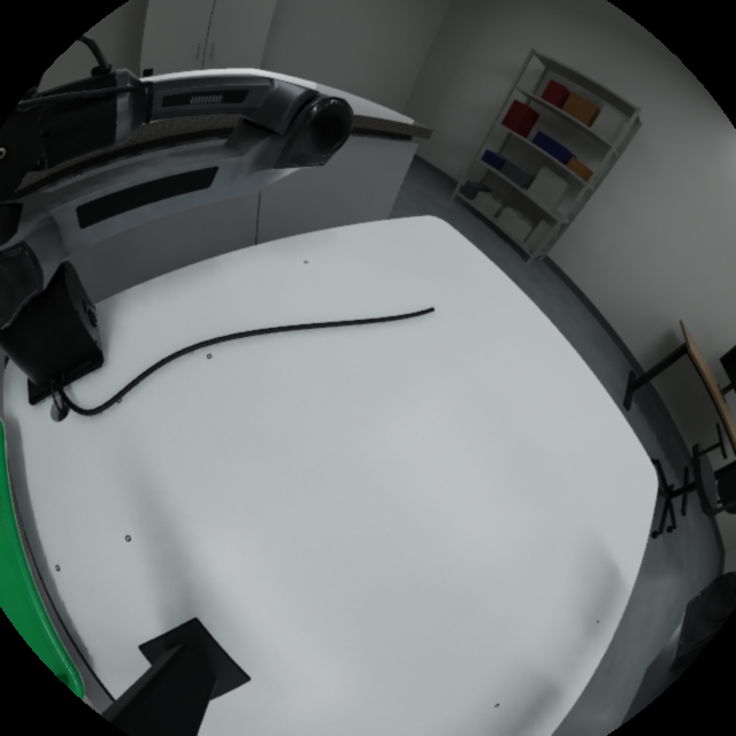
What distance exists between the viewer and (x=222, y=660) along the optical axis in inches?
4.60

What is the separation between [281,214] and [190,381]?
0.650 m

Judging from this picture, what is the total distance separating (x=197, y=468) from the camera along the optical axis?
19.1cm

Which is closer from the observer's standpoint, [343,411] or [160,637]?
[160,637]

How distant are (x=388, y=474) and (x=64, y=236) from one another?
308 mm

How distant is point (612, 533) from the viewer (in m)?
0.262

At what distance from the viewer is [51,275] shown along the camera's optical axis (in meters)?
0.115

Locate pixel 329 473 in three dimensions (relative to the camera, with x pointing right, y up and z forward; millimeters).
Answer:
(-30, -81, 222)

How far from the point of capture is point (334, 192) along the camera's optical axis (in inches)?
29.81

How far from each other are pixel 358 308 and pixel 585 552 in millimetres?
392

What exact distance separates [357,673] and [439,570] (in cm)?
10.7

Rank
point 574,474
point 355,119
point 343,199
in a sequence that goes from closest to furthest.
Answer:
1. point 574,474
2. point 355,119
3. point 343,199

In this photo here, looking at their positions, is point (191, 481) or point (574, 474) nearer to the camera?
point (191, 481)

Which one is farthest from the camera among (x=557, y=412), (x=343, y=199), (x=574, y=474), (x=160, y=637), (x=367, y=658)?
(x=343, y=199)

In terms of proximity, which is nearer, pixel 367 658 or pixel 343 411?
pixel 367 658

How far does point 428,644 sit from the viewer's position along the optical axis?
0.162m

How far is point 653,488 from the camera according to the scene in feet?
1.092

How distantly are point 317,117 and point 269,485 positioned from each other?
28.8cm

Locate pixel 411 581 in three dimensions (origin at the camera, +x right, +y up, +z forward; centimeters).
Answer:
(3.3, -16.4, 19.1)

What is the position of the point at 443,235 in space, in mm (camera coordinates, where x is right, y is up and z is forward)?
(134, 236, 491)

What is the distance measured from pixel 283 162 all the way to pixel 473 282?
32.9 centimetres

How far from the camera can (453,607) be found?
0.184 metres

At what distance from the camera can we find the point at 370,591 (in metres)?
0.179
